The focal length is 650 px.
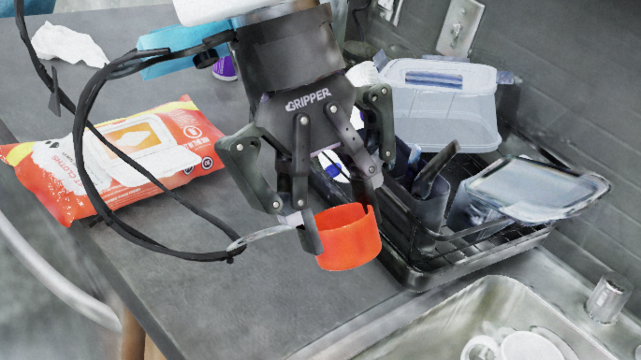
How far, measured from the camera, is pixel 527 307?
0.901 meters

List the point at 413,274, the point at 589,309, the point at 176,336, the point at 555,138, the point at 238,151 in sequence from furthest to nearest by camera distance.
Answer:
the point at 555,138
the point at 589,309
the point at 413,274
the point at 176,336
the point at 238,151

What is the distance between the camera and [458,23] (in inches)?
41.44

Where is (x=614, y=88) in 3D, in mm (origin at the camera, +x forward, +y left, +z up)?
(885, -417, 130)

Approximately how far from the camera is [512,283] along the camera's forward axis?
0.906 meters

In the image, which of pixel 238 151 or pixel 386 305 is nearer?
pixel 238 151

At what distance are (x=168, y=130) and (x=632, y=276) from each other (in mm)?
714

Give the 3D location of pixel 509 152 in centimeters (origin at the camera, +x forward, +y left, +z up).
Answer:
(105.1, -31.3, 4.5)

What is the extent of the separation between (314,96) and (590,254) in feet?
2.292

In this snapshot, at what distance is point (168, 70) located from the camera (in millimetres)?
505

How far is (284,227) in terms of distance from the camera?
50.8 cm

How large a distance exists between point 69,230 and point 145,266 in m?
0.148

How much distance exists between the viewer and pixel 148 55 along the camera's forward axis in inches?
17.45

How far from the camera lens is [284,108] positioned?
0.449m

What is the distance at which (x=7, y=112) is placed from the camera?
99.6 cm

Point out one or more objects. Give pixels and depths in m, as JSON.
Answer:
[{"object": "plastic lid", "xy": [575, 193], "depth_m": 0.859}, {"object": "black dish rack", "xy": [431, 236], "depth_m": 0.748}, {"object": "red measuring scoop", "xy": [337, 232], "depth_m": 0.466}, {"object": "food storage container", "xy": [452, 79], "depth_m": 0.853}, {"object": "crumpled white tissue", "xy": [80, 49], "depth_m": 1.168}]

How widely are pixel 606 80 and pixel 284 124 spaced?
2.056 ft

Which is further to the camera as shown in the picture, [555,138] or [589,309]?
[555,138]
